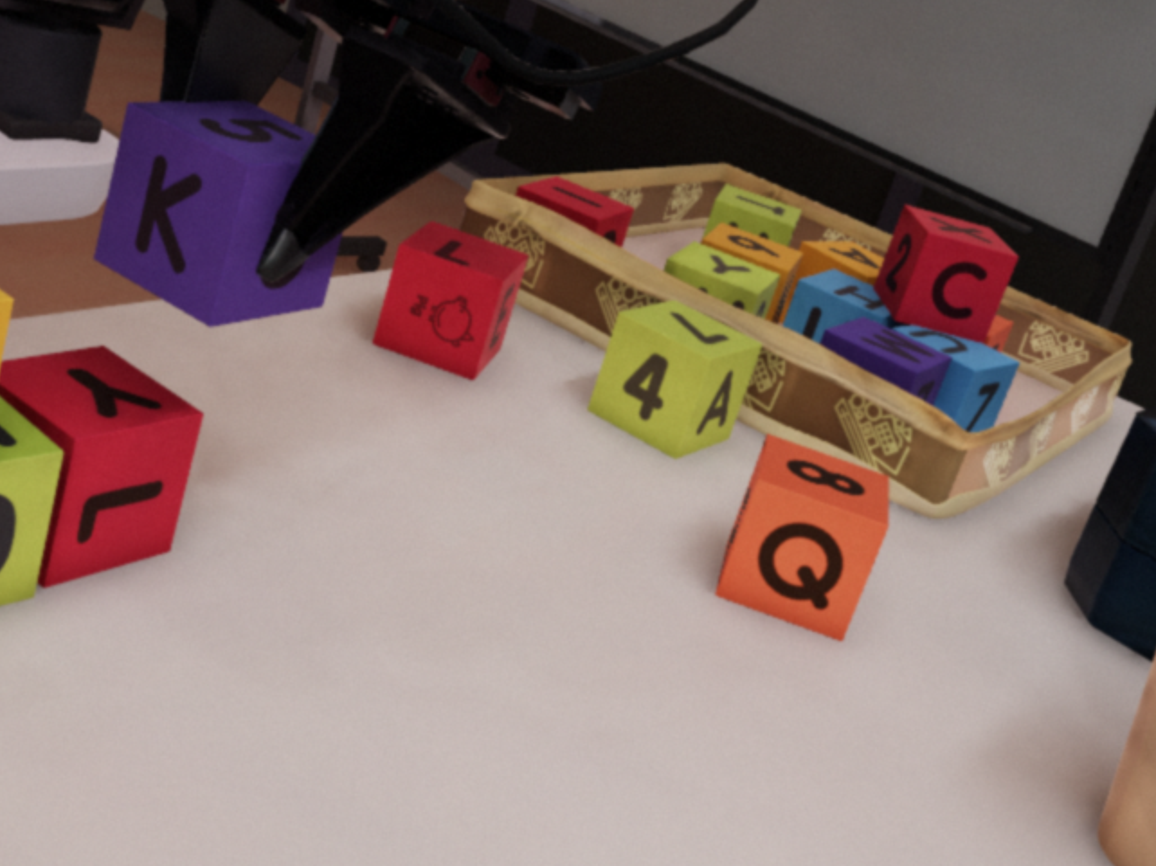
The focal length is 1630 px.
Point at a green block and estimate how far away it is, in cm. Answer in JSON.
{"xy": [658, 375], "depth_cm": 72.0}
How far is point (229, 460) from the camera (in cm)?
59.9
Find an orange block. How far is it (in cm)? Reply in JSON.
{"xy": [827, 524], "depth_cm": 59.3}
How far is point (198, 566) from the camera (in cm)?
52.5
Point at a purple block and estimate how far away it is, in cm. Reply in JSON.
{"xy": [184, 175], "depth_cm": 46.4}
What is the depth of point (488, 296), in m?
0.724
